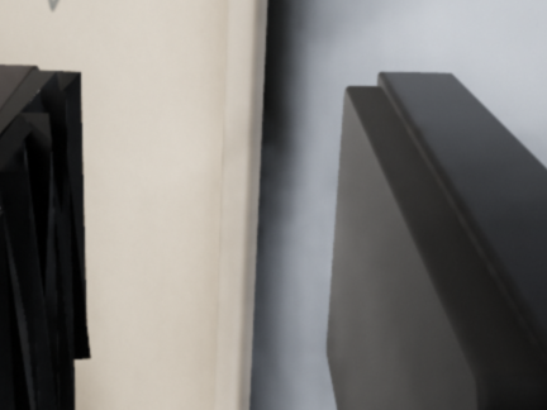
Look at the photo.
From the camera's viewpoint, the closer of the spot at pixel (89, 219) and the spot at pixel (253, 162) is the spot at pixel (253, 162).
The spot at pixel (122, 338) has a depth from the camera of 13 cm.
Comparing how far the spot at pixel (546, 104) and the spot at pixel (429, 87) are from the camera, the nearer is the spot at pixel (429, 87).
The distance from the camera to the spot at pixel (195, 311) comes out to 12 cm.
